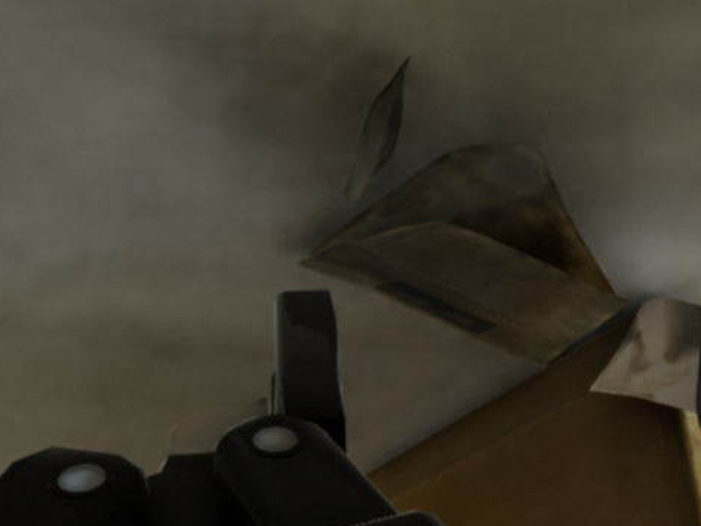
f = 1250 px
Point x=575, y=497 appears at a camera distance of 25.6 centimetres.
The vector from point x=577, y=175 to the torn packet at x=455, y=257 has a length of 3.4 centimetres.
Taking point x=577, y=175 as the reference, point x=575, y=365 is farther away by 5.2 centimetres.
From the viewpoint of this photo, the torn packet at x=455, y=257 is 19.4 centimetres away.
From the look of it, point x=695, y=15 is 18.1 centimetres from the camera.
